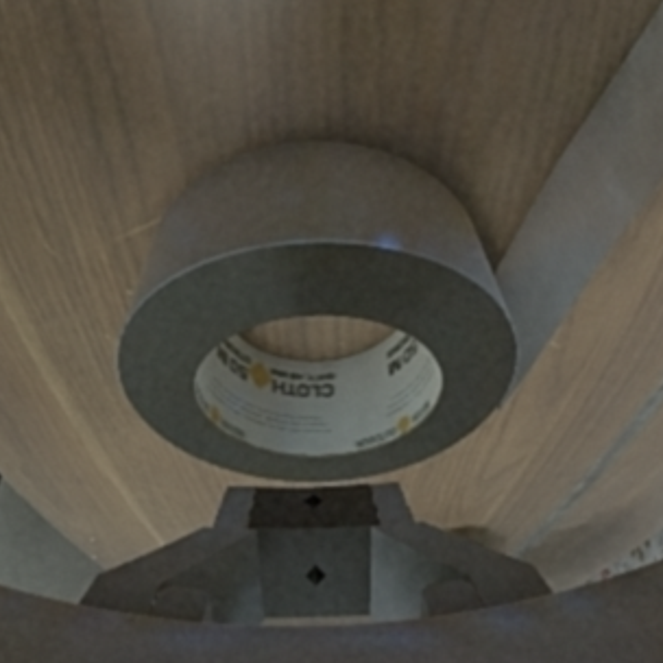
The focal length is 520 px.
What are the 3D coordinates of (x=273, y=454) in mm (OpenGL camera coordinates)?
(-21, -47, -192)

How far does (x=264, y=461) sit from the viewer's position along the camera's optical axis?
0.197 metres

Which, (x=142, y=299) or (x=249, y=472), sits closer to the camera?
(x=142, y=299)

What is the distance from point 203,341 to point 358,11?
0.327ft

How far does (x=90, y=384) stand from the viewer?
0.244 m

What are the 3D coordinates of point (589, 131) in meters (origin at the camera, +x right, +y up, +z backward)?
(0.083, 0.059, -0.141)

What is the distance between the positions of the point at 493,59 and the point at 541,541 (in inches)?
21.01

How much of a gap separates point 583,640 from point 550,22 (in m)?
0.148

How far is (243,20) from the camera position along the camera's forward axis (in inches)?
4.64

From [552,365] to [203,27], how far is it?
22.0 cm

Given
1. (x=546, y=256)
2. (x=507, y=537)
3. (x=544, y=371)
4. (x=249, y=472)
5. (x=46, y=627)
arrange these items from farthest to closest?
(x=507, y=537)
(x=544, y=371)
(x=249, y=472)
(x=546, y=256)
(x=46, y=627)

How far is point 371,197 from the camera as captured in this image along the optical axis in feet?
0.426

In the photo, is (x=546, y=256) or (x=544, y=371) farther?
(x=544, y=371)

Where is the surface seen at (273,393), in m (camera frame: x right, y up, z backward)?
(-0.023, -0.026, -0.209)

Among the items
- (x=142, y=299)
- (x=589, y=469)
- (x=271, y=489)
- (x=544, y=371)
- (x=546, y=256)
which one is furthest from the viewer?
(x=589, y=469)

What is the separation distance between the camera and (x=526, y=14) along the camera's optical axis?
4.65 inches

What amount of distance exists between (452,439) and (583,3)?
6.16 inches

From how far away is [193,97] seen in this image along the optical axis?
5.29 inches

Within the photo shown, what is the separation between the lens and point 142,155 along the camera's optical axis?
14.8 centimetres

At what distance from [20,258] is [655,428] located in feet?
1.331

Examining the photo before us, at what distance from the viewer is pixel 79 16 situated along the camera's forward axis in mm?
112

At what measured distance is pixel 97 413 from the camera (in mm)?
265

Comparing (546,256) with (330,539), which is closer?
(330,539)
